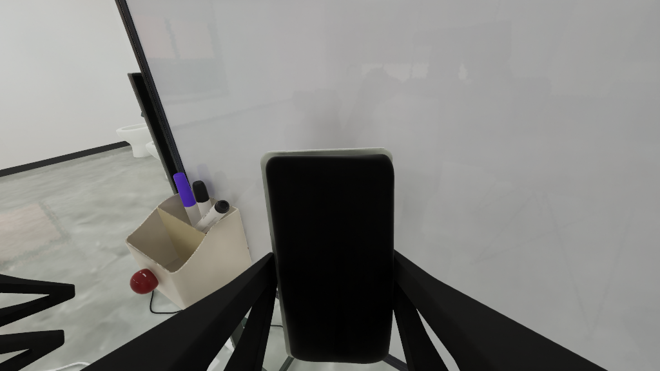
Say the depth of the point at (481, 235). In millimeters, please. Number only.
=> 166
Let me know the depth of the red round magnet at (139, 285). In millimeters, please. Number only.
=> 271
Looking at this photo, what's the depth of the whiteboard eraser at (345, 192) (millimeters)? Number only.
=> 81
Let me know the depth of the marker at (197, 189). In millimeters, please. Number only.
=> 307
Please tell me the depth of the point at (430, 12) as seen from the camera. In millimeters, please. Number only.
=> 126
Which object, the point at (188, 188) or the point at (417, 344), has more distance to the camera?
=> point at (188, 188)
